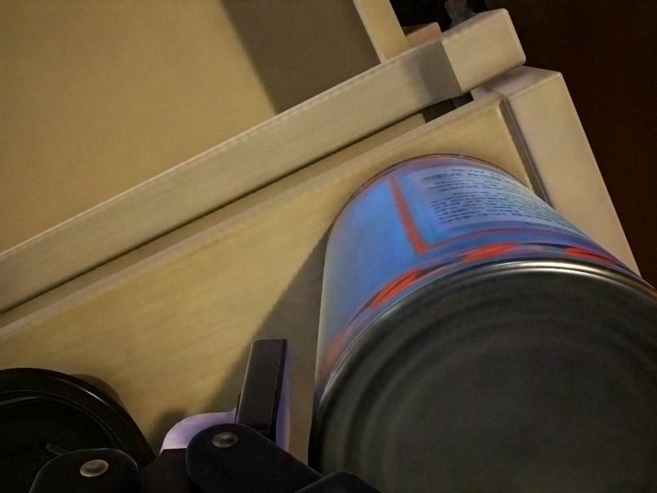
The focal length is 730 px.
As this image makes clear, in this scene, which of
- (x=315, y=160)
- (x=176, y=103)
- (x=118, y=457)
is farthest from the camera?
(x=176, y=103)

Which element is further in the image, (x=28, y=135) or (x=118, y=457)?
(x=28, y=135)

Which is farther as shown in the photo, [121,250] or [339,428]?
[121,250]

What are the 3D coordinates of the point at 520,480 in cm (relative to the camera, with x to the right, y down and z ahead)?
(3.5, 4.2, 13.2)

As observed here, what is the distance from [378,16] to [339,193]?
0.348 feet

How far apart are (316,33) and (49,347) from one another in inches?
8.88

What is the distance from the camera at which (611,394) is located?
0.414ft

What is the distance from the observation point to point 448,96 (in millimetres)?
254

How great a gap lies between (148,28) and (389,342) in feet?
1.06

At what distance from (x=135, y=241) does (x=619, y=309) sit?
0.20m

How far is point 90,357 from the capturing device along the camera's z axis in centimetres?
25.0

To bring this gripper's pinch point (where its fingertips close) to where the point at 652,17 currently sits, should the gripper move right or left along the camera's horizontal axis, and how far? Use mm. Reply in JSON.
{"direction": "right", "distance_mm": 135}

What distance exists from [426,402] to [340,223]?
0.10 meters

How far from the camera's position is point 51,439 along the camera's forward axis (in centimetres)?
25.6

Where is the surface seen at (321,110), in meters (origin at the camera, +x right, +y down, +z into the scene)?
(-0.002, -0.049, 0.264)

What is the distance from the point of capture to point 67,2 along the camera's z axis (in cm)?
39.2

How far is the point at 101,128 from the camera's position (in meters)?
0.41

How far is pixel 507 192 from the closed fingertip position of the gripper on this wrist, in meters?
0.04

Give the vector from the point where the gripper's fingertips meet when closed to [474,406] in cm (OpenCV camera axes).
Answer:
(-0.9, 0.4, -4.1)

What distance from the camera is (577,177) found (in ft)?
0.74

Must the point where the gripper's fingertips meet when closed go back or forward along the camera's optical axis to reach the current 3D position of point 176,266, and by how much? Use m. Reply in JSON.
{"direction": "forward", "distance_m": 0.071}

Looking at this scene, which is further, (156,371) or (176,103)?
(176,103)

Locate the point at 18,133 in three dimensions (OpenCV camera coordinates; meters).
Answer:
(-0.174, -0.063, 0.412)

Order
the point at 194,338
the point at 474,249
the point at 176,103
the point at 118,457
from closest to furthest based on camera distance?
the point at 118,457, the point at 474,249, the point at 194,338, the point at 176,103

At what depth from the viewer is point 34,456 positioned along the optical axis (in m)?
0.26

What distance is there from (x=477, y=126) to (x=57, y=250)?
0.540 feet

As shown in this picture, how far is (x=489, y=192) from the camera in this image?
0.17 meters
